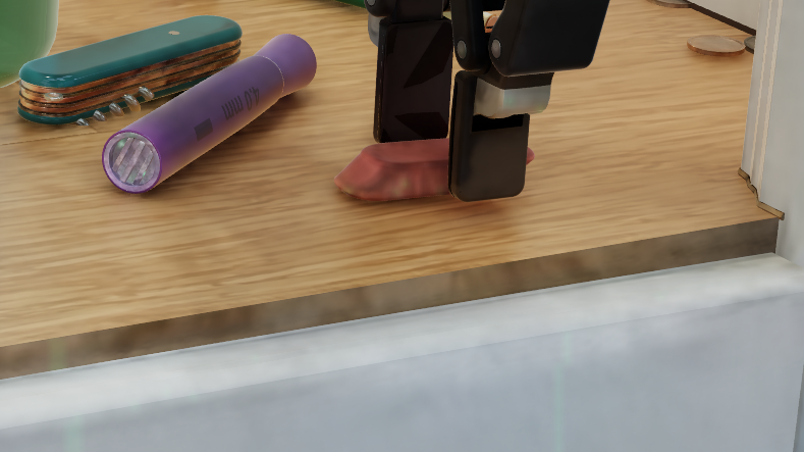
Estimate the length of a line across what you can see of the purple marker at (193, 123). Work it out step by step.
True size ~ 1.8 cm
Edge pixels: (177, 96), (209, 149)
Apparent size = sqrt((209 - 177)**2 + (149 - 96)**2) = 62 px
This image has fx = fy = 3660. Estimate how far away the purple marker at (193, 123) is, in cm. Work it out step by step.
Depth = focal length * true size / apparent size = 3660 * 1.8 / 62 = 106.3 cm
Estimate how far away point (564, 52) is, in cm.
98.7
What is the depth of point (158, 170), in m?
1.01
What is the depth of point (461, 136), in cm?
101.4
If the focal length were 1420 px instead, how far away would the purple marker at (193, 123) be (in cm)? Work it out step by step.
Depth = focal length * true size / apparent size = 1420 * 1.8 / 62 = 41.2 cm
